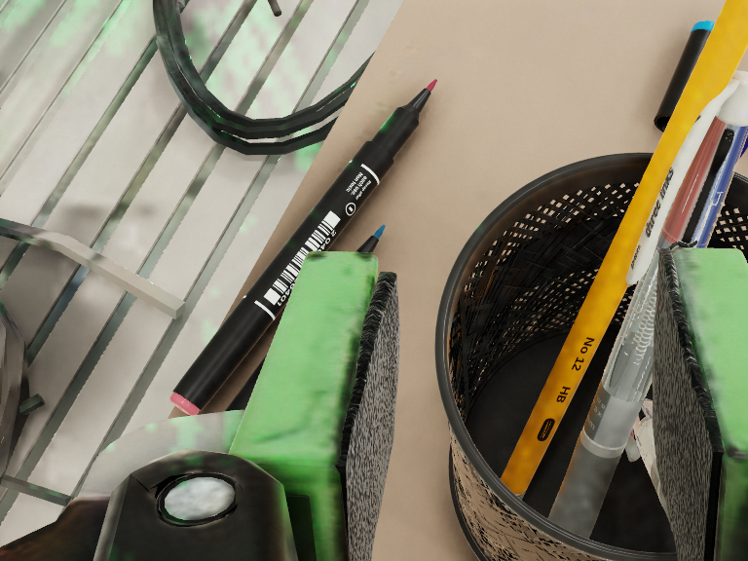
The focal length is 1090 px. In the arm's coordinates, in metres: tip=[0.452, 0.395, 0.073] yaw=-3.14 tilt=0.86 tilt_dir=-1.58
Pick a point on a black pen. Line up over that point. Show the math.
Black pen: at (190, 385)
Where the gripper would land: (509, 506)
Offset right in the image ≈ -0.083 m
Offset up in the image ≈ 0.050 m
Image right, in the arm's axes = (cos(yaw), sin(yaw)) = (cos(-3.14), sin(-3.14)) = (-1.000, -0.002)
Image up, in the arm's axes = (-sin(yaw), cos(yaw)) = (0.002, -1.000)
Move = offset right · image right + offset up · image up = -0.083 · (-1.000, -0.002) + 0.050 · (0.002, -1.000) = (0.083, -0.050) m
Target = tip + move = (0.452, 0.395) + (0.083, -0.050) = (0.535, 0.345) m
Length of the move = √(0.083² + (-0.050)²) = 0.097 m
Lined up already (within 0.02 m)? 0.097 ≥ 0.02, so no
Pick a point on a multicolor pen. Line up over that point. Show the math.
Multicolor pen: at (686, 184)
Where the gripper would land: (509, 506)
Offset right in the image ≈ 0.035 m
Offset up in the image ≈ 0.062 m
Image right, in the arm's axes = (cos(yaw), sin(yaw)) = (cos(-3.14), sin(-3.14)) = (-1.000, -0.002)
Image up, in the arm's axes = (-sin(yaw), cos(yaw)) = (0.002, -1.000)
Move = offset right · image right + offset up · image up = 0.035 · (-1.000, -0.002) + 0.062 · (0.002, -1.000) = (-0.035, -0.062) m
Target = tip + move = (0.452, 0.395) + (-0.035, -0.062) = (0.417, 0.333) m
Length of the move = √((-0.035)² + (-0.062)²) = 0.071 m
Lined up already (within 0.02 m)? 0.071 ≥ 0.02, so no
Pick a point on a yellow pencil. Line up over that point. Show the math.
Yellow pencil: at (712, 78)
Where the gripper would land: (509, 506)
Offset right in the image ≈ 0.037 m
Offset up in the image ≈ 0.073 m
Image right, in the arm's axes = (cos(yaw), sin(yaw)) = (cos(-3.14), sin(-3.14)) = (-1.000, -0.002)
Image up, in the arm's axes = (-sin(yaw), cos(yaw)) = (0.002, -1.000)
Move = offset right · image right + offset up · image up = 0.037 · (-1.000, -0.002) + 0.073 · (0.002, -1.000) = (-0.037, -0.073) m
Target = tip + move = (0.452, 0.395) + (-0.037, -0.073) = (0.415, 0.322) m
Length of the move = √((-0.037)² + (-0.073)²) = 0.082 m
Lined up already (within 0.02 m)? 0.082 ≥ 0.02, so no
